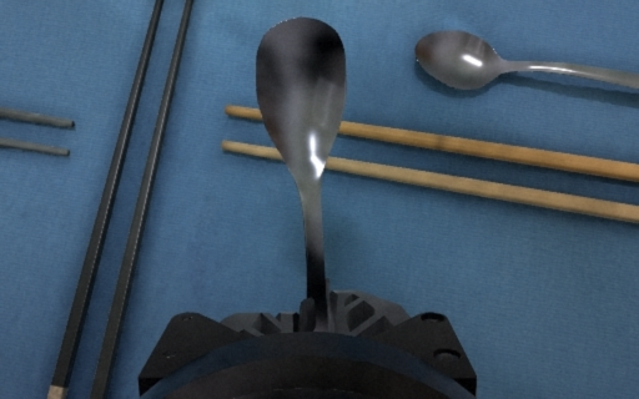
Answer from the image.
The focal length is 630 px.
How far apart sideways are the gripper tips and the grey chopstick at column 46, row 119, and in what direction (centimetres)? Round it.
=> left: 12 centimeters
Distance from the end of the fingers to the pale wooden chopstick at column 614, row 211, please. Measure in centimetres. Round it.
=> 15 centimeters
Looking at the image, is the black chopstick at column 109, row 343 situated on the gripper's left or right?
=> left
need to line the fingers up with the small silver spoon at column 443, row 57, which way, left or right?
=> right
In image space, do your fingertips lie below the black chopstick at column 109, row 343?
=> no
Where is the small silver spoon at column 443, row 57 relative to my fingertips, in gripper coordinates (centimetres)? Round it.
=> right: 6 centimeters; up: 8 centimeters; forward: 11 centimeters
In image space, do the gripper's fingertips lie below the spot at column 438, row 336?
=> no
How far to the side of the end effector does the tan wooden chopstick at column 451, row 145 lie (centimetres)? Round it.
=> right: 6 centimeters
